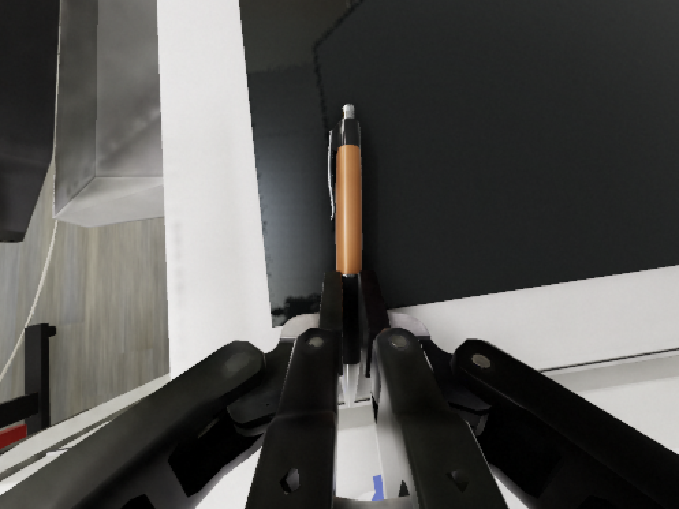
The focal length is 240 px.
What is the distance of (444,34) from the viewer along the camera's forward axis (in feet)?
0.47

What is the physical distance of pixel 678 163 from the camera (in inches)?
5.21

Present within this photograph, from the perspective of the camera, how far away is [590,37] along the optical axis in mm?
144

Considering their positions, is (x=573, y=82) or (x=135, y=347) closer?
(x=573, y=82)

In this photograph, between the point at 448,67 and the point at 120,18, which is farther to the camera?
the point at 120,18

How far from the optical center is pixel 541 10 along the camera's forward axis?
147 millimetres

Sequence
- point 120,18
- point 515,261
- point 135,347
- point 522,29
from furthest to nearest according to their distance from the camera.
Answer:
point 135,347 > point 120,18 > point 522,29 > point 515,261

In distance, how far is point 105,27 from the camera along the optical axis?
17.8 cm

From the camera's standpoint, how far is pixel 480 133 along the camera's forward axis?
135 millimetres

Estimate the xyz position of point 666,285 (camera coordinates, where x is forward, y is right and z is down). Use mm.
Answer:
(124, 165, 16)

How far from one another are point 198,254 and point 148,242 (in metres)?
1.33

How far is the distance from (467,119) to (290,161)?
0.339ft

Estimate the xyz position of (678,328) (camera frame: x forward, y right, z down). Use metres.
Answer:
(0.120, 0.167, 0.036)

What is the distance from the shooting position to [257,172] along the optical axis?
0.428ft

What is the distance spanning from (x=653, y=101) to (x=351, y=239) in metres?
0.20

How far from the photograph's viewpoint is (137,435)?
0.142 ft

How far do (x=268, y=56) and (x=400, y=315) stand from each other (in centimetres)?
16.4
